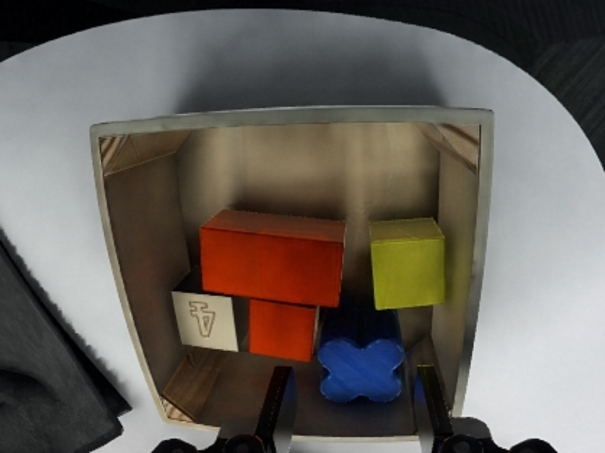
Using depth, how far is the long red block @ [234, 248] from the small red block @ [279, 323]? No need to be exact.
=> It comes to 0.04 m.
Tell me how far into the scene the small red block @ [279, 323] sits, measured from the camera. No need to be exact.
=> I'd say 0.16 m.
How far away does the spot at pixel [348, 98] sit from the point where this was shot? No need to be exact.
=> Depth: 0.16 m.
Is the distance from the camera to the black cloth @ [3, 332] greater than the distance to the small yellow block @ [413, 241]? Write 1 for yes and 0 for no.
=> 1
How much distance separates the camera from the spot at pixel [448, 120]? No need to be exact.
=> It's 0.10 m away.
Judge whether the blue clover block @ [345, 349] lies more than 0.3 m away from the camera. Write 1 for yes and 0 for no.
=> 0
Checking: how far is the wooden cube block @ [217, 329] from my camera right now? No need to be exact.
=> The camera is 0.17 m from the wooden cube block @ [217, 329].
